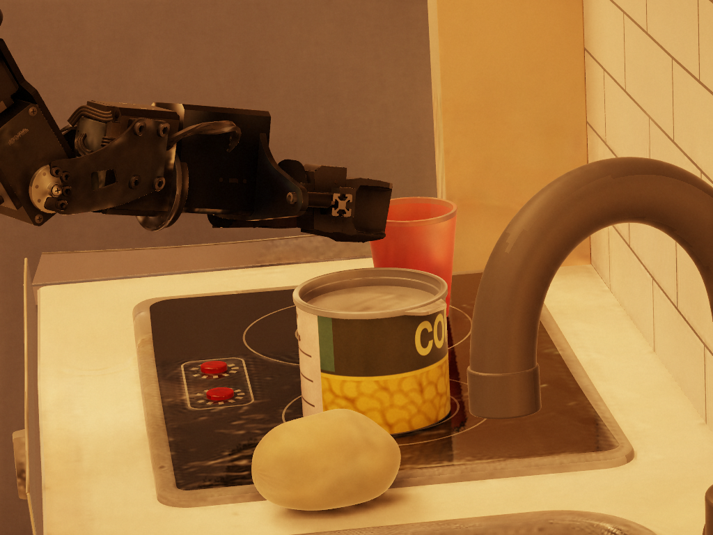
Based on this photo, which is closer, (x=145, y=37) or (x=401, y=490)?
(x=401, y=490)

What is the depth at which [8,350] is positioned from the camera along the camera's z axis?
1.576 meters

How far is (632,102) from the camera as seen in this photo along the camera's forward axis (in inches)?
49.78

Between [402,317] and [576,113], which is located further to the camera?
[576,113]

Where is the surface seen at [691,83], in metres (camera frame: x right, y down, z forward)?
(0.137, -0.075, 1.143)

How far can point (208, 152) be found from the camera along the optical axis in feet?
3.971

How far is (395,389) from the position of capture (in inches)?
45.50

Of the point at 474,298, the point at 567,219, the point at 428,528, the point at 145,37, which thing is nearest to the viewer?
the point at 567,219

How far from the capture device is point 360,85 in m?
1.568

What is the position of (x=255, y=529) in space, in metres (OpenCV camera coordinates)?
(-0.039, 0.102, 1.081)

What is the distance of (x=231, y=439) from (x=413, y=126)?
0.444 metres

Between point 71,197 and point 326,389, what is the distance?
0.439 ft

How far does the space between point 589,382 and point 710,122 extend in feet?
0.500

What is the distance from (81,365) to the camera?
50.72 inches

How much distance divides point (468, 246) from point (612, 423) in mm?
248

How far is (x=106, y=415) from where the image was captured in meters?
1.219

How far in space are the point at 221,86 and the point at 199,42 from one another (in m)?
0.028

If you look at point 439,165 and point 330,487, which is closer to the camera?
point 330,487

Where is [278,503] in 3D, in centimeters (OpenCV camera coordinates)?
(-3.0, 9.2, 108.2)

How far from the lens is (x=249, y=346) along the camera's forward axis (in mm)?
1288

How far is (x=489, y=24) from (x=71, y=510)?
0.377m

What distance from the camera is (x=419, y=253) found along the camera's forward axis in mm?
1287

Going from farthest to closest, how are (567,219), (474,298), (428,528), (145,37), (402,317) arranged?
(145,37) > (474,298) > (402,317) > (428,528) > (567,219)
